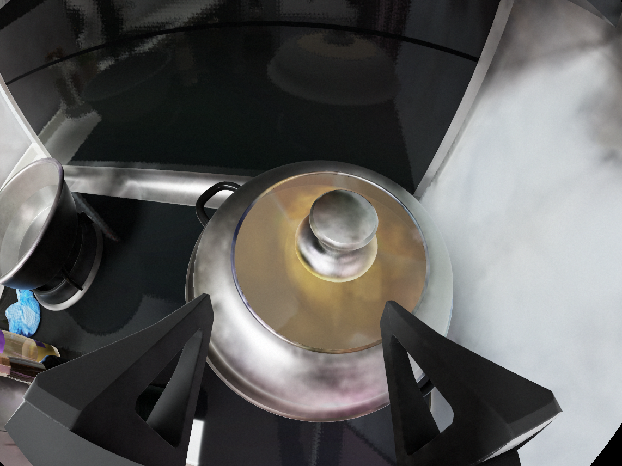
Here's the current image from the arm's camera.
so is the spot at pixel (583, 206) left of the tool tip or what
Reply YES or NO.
NO
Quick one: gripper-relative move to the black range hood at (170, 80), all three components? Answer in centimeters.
left 18, up 12, forward 28
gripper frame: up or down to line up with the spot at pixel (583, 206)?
up
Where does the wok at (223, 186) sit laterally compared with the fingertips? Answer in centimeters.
left 10
